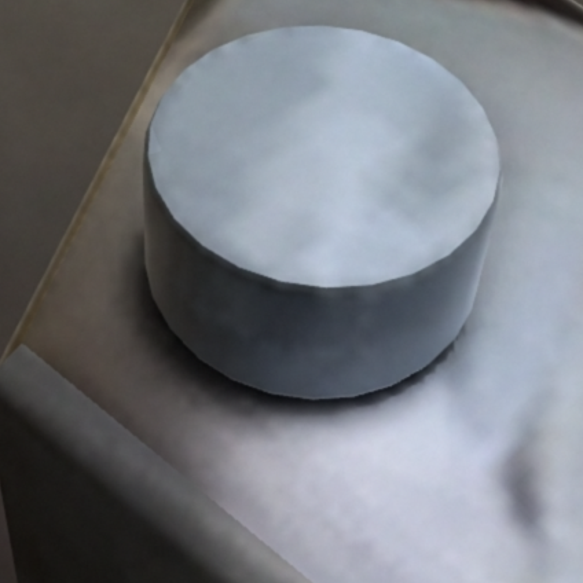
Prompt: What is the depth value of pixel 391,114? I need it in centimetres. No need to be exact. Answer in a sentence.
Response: Measured from the camera, pixel 391,114 is 16 centimeters away.

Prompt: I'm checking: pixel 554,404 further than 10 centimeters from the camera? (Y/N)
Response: Y

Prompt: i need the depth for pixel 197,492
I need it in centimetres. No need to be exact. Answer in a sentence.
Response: The distance between the lens and pixel 197,492 is 16 centimeters.

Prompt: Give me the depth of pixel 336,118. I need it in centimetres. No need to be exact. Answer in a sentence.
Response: The depth of pixel 336,118 is 16 centimeters.

